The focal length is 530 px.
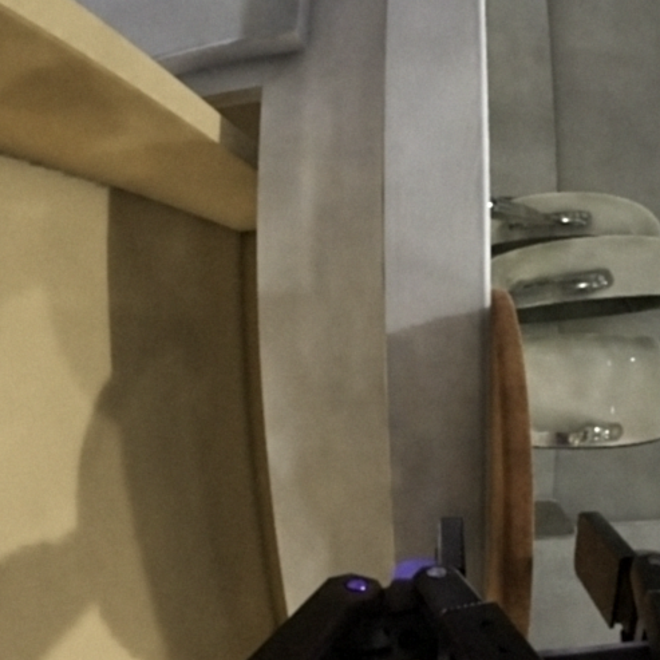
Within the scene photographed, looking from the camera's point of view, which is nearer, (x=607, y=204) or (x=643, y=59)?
(x=607, y=204)

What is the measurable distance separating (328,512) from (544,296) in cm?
25.9

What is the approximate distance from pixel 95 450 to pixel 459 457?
0.173 m

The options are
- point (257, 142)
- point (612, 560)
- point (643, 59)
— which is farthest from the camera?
point (643, 59)

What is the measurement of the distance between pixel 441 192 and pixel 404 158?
18 mm

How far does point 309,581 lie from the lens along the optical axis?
23.5 cm

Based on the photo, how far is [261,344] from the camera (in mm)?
237

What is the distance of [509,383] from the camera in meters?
0.145

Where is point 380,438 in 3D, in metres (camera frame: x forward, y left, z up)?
(0.226, -0.022, -0.047)

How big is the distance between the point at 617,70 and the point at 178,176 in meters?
0.827

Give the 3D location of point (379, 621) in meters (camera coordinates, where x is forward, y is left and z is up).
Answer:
(0.104, -0.009, -0.064)

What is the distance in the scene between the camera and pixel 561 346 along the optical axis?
1.694 ft

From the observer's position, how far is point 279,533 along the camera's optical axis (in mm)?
238

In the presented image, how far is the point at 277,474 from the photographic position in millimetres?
237

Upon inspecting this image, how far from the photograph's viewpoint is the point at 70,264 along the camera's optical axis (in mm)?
231

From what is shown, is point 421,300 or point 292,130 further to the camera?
point 292,130

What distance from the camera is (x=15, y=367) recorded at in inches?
7.61

